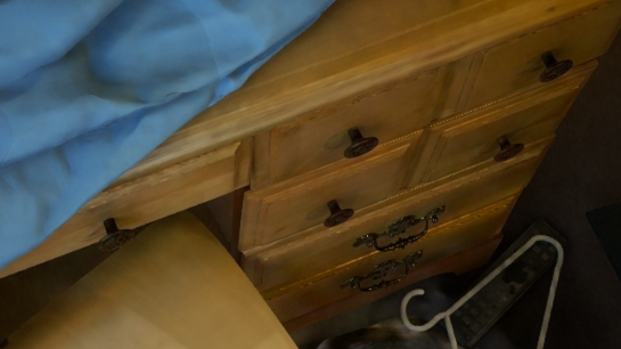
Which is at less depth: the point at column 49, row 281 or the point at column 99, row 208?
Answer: the point at column 99, row 208
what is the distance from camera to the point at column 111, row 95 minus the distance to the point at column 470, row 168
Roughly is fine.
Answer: approx. -0.44 m
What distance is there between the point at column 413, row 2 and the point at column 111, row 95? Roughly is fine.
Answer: approx. 0.25 m
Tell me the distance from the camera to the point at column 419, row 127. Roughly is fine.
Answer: approx. 1.17 m
